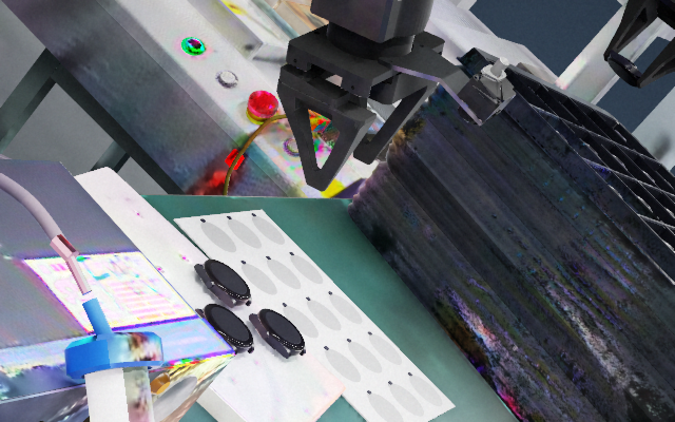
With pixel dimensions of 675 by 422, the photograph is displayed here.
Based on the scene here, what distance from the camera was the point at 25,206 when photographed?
731 mm

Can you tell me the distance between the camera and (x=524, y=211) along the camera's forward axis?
1337mm

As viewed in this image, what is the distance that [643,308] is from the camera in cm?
126.3

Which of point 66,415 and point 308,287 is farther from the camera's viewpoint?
point 308,287

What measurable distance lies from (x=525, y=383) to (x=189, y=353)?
54.9 cm

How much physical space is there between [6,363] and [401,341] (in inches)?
24.35

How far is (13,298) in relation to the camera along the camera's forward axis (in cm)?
73.7

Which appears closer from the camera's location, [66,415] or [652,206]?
[66,415]

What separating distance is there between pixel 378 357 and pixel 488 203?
221 mm

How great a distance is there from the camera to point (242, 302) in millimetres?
1048

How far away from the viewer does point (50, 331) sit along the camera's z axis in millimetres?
736

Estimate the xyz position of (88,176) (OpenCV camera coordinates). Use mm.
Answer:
(-173, -24, 1063)

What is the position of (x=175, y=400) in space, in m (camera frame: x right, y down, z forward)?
(-0.088, 0.103, 0.834)

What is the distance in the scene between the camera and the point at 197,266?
1.05 meters

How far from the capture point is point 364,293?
1.30 metres

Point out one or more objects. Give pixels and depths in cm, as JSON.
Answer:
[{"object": "black compartment tray", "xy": [639, 226], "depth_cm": 127.1}]

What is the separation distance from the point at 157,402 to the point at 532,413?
1.832 ft

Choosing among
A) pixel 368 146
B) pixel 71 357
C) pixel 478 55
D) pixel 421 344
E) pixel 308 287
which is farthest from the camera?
pixel 478 55
